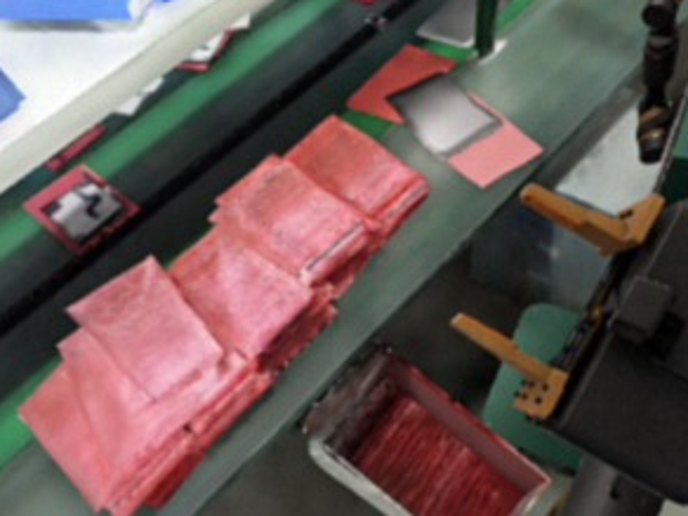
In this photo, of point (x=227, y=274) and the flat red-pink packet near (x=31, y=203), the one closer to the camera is point (x=227, y=274).
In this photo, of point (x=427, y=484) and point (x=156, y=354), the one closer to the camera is point (x=156, y=354).
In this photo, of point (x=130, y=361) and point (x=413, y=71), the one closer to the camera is point (x=130, y=361).
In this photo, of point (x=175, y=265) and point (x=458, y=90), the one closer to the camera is point (x=175, y=265).
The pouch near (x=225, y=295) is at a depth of 98.7 cm.
